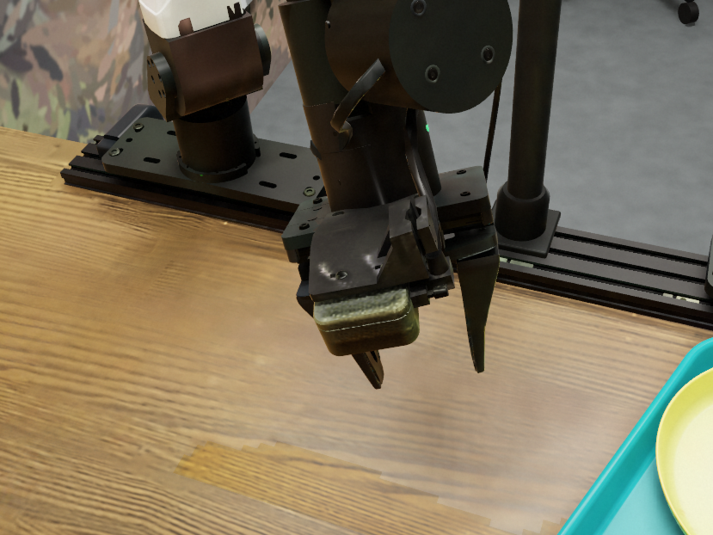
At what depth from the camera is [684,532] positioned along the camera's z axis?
511 millimetres

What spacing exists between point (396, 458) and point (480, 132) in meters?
1.556

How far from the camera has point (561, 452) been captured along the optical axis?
57.7 cm

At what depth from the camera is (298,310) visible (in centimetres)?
68.1

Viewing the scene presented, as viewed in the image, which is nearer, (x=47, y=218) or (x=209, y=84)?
(x=209, y=84)

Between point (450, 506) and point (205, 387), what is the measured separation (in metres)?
0.195

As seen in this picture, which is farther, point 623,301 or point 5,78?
point 5,78

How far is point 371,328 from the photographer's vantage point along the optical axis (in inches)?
14.52

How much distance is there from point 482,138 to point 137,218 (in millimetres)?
1377

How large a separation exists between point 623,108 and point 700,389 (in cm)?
161.6

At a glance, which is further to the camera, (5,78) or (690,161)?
(690,161)

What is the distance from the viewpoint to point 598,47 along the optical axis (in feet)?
7.483

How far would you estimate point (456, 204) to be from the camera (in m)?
0.413

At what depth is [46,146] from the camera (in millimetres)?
852

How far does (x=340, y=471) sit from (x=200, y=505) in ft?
0.299

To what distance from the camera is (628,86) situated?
2.149 meters

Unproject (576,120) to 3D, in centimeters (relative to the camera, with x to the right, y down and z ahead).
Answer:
(51.2, -34.1, 206.1)

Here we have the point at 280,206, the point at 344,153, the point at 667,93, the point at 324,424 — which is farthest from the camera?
the point at 667,93

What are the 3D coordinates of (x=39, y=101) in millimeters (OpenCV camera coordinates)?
(-505, -265, 1409)

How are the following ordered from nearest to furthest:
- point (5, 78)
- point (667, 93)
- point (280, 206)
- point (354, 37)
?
1. point (354, 37)
2. point (280, 206)
3. point (5, 78)
4. point (667, 93)

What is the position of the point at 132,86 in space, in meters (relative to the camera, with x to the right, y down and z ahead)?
(-0.417, -0.338, 1.649)

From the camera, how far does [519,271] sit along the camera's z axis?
674 millimetres

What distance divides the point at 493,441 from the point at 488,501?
0.146 ft
